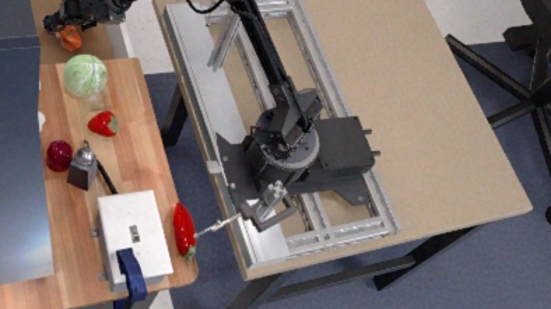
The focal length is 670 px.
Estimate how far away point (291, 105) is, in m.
0.914
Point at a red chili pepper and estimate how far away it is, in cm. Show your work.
Pixel: (186, 224)
Endpoints: (184, 208), (184, 258)
Span in the image = 258 - 208 = 50 px
Physical span ≈ 7.5 cm
Distance = focal length * physical span / span in the image = 670 * 7.5 / 50 = 100.5 cm
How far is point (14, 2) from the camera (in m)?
0.472
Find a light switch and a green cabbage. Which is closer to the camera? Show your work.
Light switch: at (116, 211), depth ≈ 90.6 cm
Green cabbage: at (76, 70), depth ≈ 99.9 cm
Depths: 90.6 < 99.9
Answer: light switch
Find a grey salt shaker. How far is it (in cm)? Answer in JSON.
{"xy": [79, 167], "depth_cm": 93.1}
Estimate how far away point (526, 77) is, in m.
2.099
